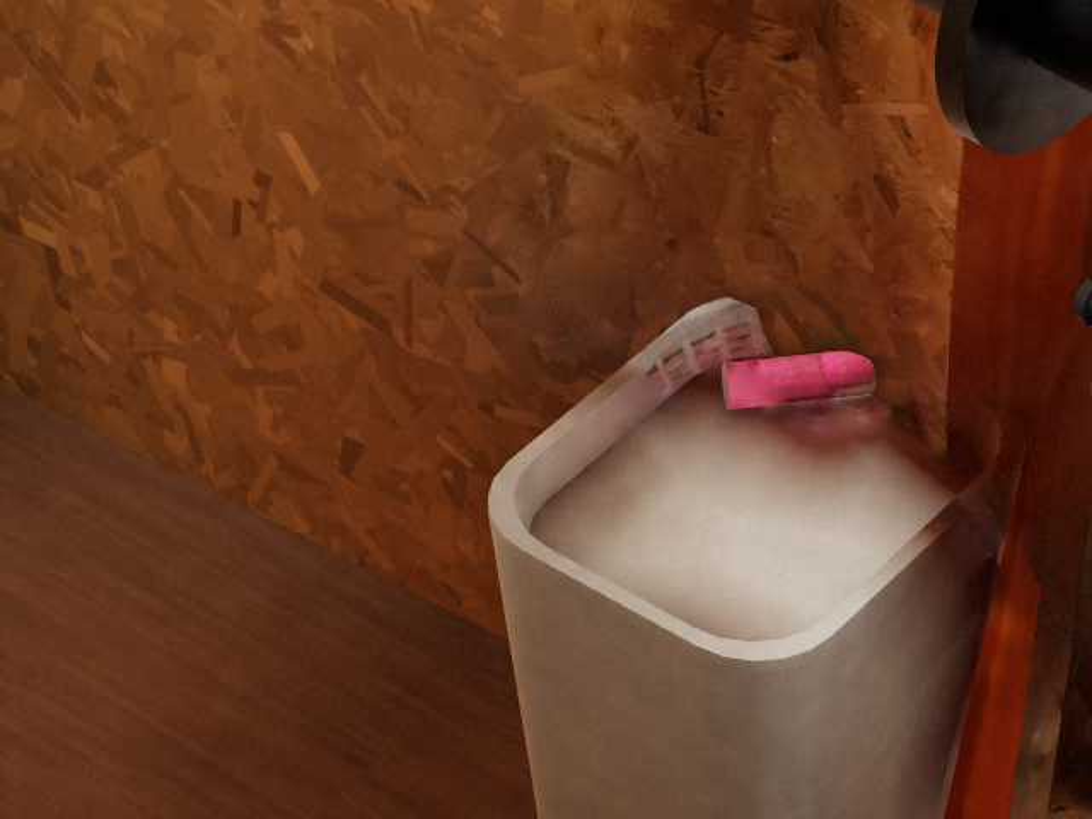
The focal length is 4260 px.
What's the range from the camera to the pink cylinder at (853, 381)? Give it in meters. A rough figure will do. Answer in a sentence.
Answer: The depth is 2.9 meters.
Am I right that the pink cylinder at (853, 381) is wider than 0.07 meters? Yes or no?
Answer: No.
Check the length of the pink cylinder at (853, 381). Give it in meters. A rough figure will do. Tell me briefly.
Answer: 0.1 meters or so.
